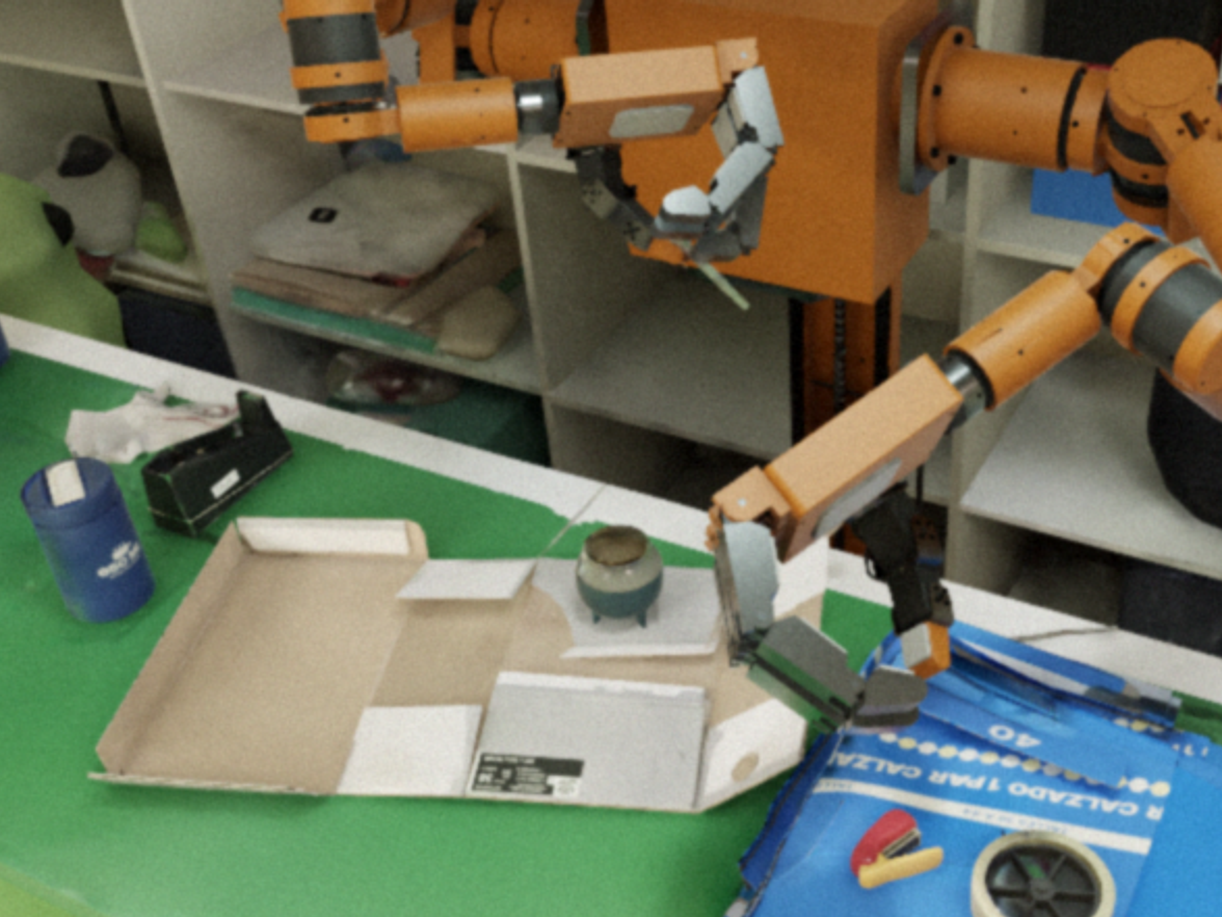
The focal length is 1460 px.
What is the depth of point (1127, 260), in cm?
92.1
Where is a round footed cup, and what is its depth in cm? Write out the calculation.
Position in the image: (628, 568)
Opposite edges: (619, 524), (619, 619)
Size in pixels = 619 - 524 = 95 px
Actual size ≈ 8.9 cm
Depth = focal length · actual size / size in pixels = 1460 · 8.9 / 95 = 136.8 cm
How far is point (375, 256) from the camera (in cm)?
278.4
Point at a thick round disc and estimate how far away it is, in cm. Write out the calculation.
Position in the image: (1021, 876)
Opposite edges: (971, 898), (1116, 898)
Size in pixels = 1116 - 971 = 145 px
Actual size ≈ 9.3 cm
Depth = focal length · actual size / size in pixels = 1460 · 9.3 / 145 = 93.6 cm
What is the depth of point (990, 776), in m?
1.066
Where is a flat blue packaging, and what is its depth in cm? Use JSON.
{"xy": [1008, 703], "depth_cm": 112.7}
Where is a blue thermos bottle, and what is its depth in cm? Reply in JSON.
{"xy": [119, 566], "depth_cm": 139.1}
